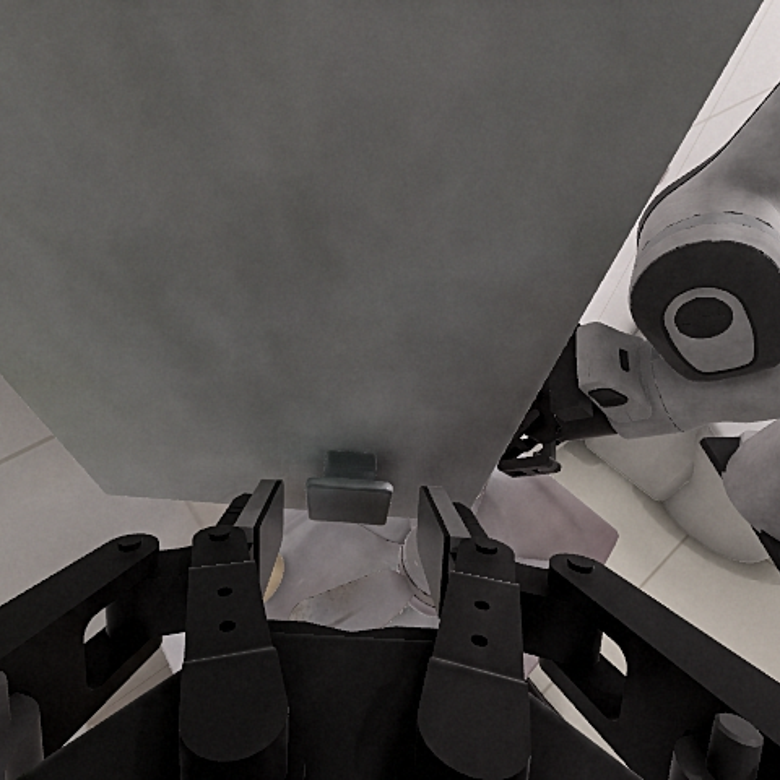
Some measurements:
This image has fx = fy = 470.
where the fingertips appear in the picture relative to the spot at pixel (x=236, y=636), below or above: Above
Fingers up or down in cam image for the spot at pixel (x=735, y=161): Up
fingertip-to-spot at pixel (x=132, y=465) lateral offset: Left: 8 centimeters
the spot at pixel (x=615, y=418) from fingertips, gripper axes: Right: 24 centimeters, down: 3 centimeters, forward: 28 centimeters
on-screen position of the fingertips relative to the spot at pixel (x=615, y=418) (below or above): Below
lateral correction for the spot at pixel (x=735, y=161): Right: 30 centimeters
